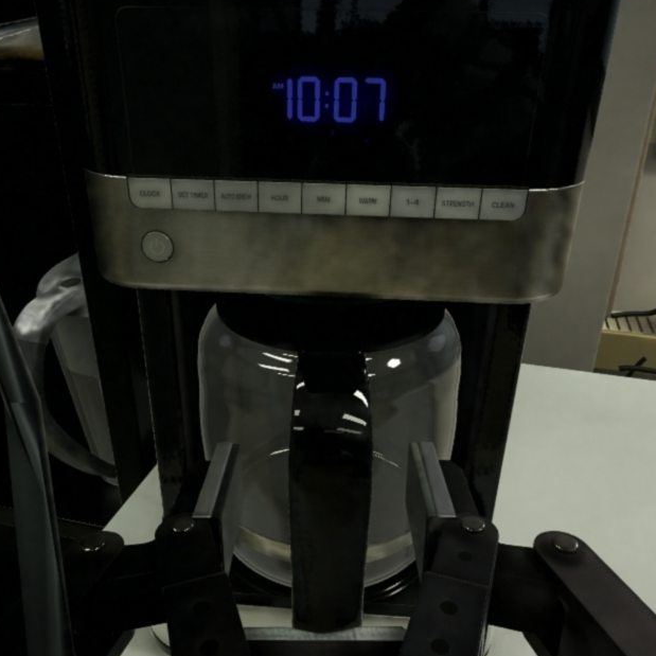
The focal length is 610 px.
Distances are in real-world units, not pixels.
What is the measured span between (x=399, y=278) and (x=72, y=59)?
14.4 centimetres

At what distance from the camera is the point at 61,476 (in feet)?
2.24

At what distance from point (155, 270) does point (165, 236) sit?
16 mm

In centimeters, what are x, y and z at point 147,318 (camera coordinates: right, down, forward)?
(-9.4, -0.5, 31.7)

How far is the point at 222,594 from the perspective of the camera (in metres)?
0.11

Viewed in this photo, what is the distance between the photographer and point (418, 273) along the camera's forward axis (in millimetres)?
234

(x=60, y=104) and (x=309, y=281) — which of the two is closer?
(x=309, y=281)

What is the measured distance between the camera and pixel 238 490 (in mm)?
173

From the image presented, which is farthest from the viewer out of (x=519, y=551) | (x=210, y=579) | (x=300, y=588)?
(x=300, y=588)

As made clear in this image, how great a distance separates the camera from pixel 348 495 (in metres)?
0.23

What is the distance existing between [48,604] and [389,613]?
0.29m

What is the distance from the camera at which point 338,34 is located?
20.0 cm

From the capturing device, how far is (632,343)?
0.73 m

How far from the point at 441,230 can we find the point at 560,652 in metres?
0.14

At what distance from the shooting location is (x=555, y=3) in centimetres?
19.2

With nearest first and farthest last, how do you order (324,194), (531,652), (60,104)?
(324,194) < (531,652) < (60,104)

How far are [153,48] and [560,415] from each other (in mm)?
501

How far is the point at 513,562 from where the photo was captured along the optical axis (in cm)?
13.2

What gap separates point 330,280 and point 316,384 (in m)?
0.04

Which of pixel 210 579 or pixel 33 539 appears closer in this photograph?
pixel 33 539

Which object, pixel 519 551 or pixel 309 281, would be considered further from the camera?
pixel 309 281

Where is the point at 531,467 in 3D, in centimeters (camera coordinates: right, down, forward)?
(17.0, 11.7, 50.7)

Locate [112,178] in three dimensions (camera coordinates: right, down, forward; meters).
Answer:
(-0.081, -0.056, 0.227)
